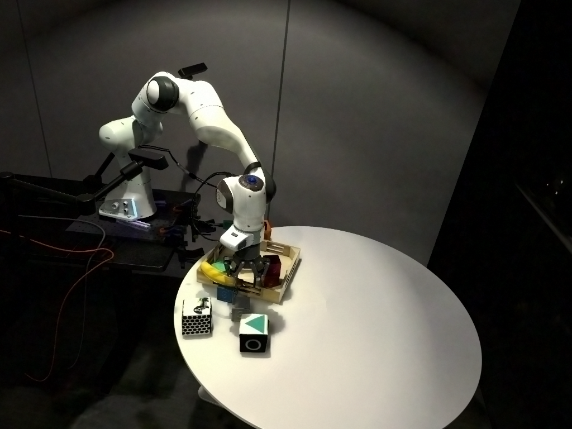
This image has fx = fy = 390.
- Estimate the distance between the camera and the yellow banana @ (211, 271). Roughly is fine. Reply in plain English.
- As far as I can tell, the yellow banana @ (211, 271) is 1.3 metres from the camera.
- From the camera's viewpoint, is the surface at (334, 70) closer in than the surface at (46, 253)? (Y/N)
- N
- Of the gray block @ (237, 301) and the surface at (395, 31), which lies nearer to the camera? Reply in plain English.
- In the depth comparison of the gray block @ (237, 301) and the surface at (395, 31), the closer one is the gray block @ (237, 301).
- From where this photo was taken, how far away is the black-and-white patterned cube @ (199, 323)? Roughly is fine. Reply in plain English.
- From where the picture was taken, the black-and-white patterned cube @ (199, 323) is about 1.1 metres away.
- Work out which of the surface at (1, 303) and the surface at (54, 100) is closer to the camera. Reply in plain English.
- In this photo, of the surface at (1, 303) and the surface at (54, 100), the one closer to the camera is the surface at (1, 303).
- What's the distance to the surface at (20, 344) from the camera position? Roughly is fine. Reply in plain English.
- The surface at (20, 344) appears at a camera distance of 1.9 metres.
